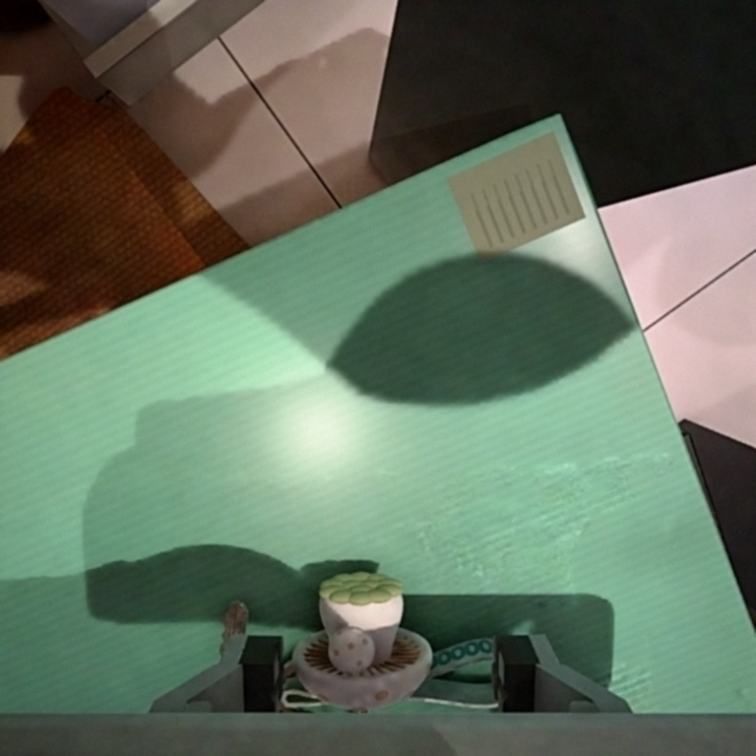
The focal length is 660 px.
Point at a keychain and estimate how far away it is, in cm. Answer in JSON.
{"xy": [388, 665], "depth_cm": 18.8}
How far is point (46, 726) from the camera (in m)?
0.13
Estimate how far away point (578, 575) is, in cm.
21.4
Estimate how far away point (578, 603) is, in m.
0.22
